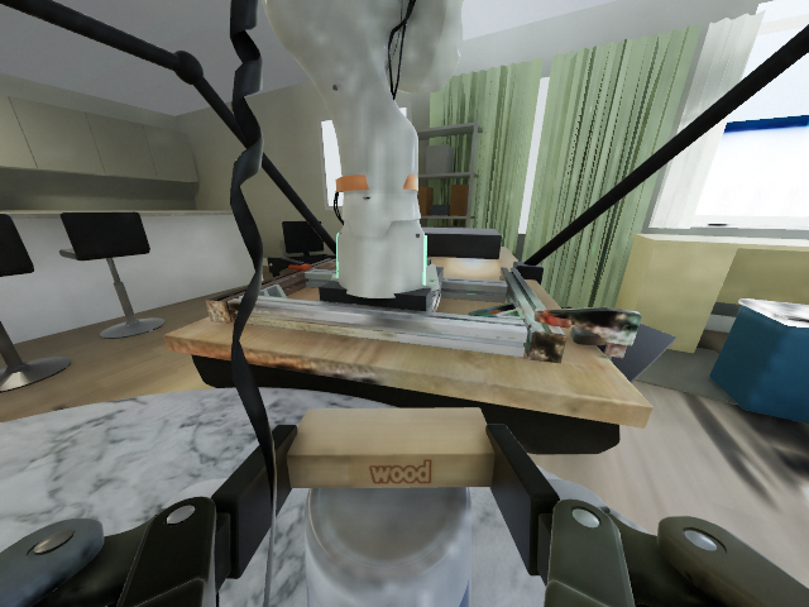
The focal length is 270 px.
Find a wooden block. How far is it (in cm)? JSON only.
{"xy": [451, 441], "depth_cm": 9.6}
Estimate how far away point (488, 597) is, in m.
0.17
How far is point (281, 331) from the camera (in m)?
0.41
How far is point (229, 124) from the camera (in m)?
0.59
